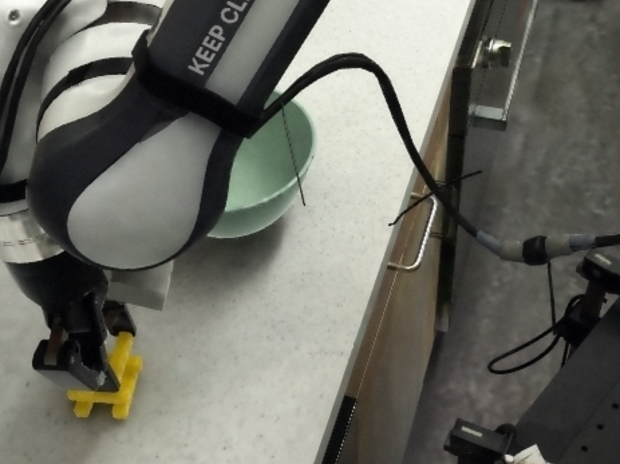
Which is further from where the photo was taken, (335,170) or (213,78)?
(335,170)

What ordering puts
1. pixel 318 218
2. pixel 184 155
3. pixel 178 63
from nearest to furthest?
pixel 178 63
pixel 184 155
pixel 318 218

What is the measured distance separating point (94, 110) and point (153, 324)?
1.317ft

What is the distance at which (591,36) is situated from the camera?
2397mm

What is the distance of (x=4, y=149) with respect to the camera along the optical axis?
51.1cm

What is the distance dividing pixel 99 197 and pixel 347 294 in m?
0.416

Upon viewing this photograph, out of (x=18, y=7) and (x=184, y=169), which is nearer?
(x=184, y=169)

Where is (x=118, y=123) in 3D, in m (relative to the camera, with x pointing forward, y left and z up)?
(0.430, 0.088, 0.050)

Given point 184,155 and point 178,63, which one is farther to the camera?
point 184,155

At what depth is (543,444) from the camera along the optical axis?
819 millimetres

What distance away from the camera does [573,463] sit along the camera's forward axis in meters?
0.791

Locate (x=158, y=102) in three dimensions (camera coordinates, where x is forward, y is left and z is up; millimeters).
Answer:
(422, 68, 58)

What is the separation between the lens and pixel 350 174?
928mm

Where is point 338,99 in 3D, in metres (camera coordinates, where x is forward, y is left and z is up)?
(1.000, -0.030, 0.140)

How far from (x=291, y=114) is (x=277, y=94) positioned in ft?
0.075

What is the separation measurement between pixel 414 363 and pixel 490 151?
52.9 cm

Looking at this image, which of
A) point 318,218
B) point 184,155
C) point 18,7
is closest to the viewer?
point 184,155

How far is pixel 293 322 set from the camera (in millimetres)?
816

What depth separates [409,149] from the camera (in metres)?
0.580

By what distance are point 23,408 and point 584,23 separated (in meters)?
2.020

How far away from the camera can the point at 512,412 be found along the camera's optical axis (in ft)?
5.665

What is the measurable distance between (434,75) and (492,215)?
1.051 m

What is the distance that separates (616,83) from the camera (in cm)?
227.8
